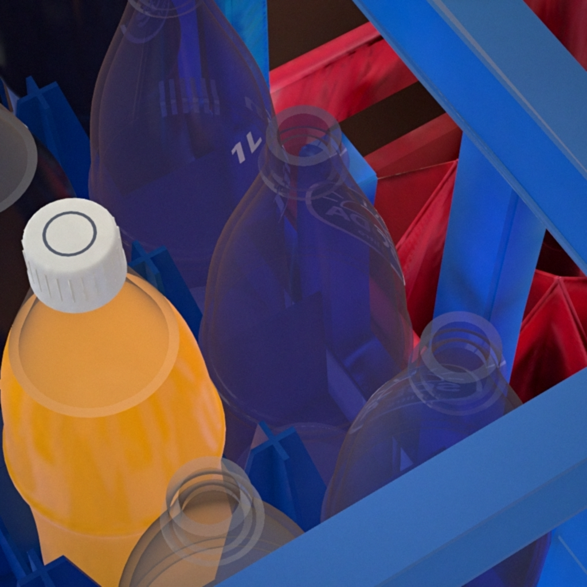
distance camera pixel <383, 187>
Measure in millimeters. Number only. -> 1070
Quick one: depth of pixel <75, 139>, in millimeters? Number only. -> 694
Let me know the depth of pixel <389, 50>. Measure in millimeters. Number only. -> 993
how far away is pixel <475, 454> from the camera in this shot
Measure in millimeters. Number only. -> 407
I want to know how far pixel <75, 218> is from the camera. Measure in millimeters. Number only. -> 502
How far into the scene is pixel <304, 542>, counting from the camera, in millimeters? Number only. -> 395
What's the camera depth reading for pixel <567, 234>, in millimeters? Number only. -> 486
